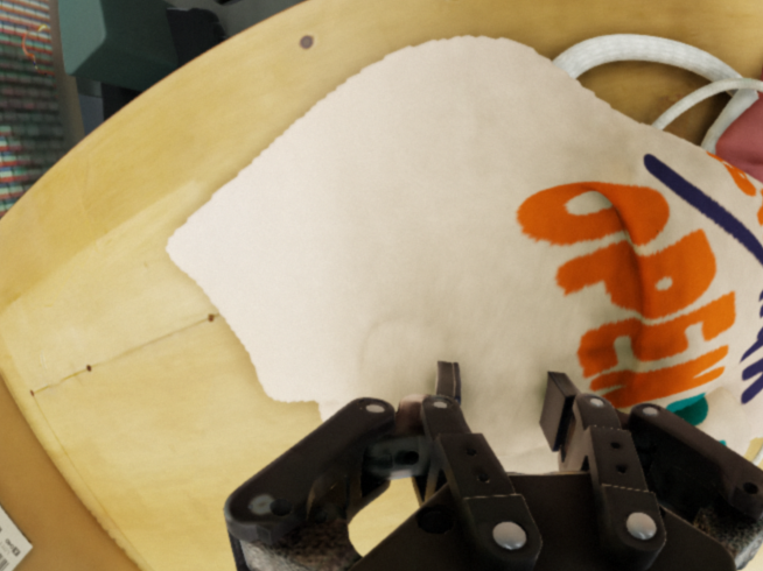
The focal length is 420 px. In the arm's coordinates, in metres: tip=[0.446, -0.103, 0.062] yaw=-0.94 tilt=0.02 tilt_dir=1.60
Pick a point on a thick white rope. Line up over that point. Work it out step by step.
Thick white rope: pixel (601, 44)
Where the gripper would land: (481, 335)
Offset right in the image ≈ 0.040 m
Offset up in the image ≈ 0.155 m
Image right, in the arm's axes = (cos(yaw), sin(yaw)) = (cos(-0.94), sin(-0.94)) = (0.590, -0.808)
Image up, in the arm's axes = (-sin(yaw), cos(yaw)) = (0.808, 0.590)
Move = offset right × image right + offset up × image up = 0.040 × (0.590, -0.808) + 0.155 × (0.808, 0.590) = (0.149, 0.059) m
Target = tip + move = (0.446, -0.103) + (0.149, 0.059) = (0.595, -0.044) m
Distance to move = √(0.149² + 0.059²) = 0.160 m
Lined up before moving (within 0.02 m)? 0.160 ≥ 0.02, so no
